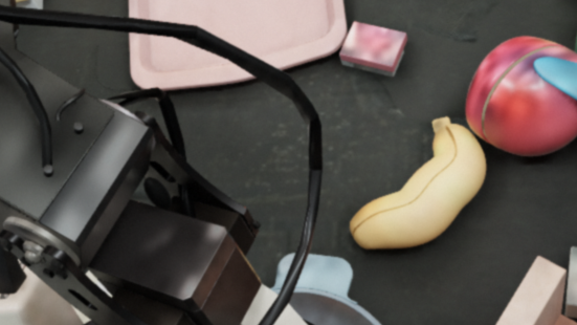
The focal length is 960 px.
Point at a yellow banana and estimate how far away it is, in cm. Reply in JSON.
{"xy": [449, 172], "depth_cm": 52.7}
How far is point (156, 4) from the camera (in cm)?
67.9
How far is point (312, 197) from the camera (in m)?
0.324
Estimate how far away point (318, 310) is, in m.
0.509
